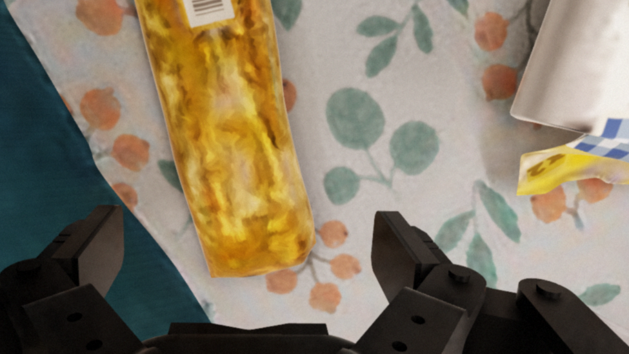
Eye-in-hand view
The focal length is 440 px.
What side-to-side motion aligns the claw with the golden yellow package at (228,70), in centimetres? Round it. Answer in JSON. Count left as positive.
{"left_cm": 1}
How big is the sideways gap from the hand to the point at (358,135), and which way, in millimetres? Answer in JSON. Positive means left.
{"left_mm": -61}
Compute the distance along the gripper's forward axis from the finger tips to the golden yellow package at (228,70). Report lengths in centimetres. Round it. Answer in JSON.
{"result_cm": 7}
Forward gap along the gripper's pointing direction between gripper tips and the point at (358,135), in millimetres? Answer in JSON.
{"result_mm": 97}
